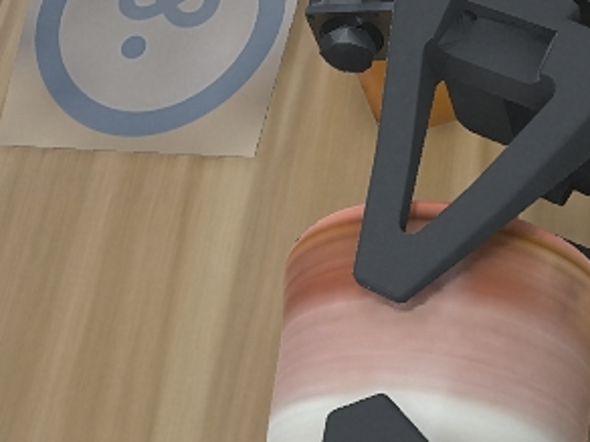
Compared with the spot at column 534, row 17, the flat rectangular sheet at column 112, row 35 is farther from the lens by 45 cm.
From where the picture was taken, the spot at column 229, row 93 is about 70 cm away.
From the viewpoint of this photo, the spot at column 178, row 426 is 60 cm away.
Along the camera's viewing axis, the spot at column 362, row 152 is 65 cm out.
